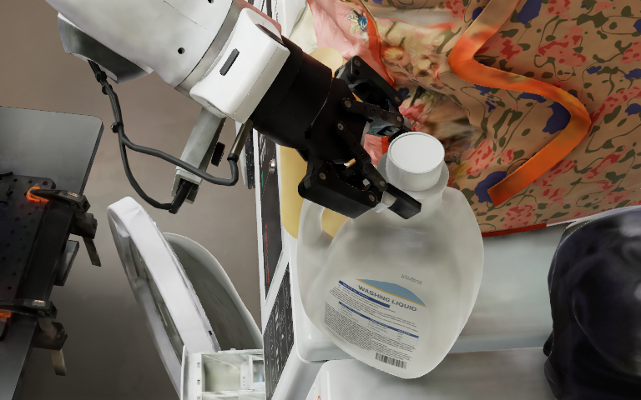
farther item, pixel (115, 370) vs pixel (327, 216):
pixel (115, 370)
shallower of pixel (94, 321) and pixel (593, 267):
pixel (593, 267)
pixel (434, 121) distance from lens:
104 cm
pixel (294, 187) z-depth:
104 cm
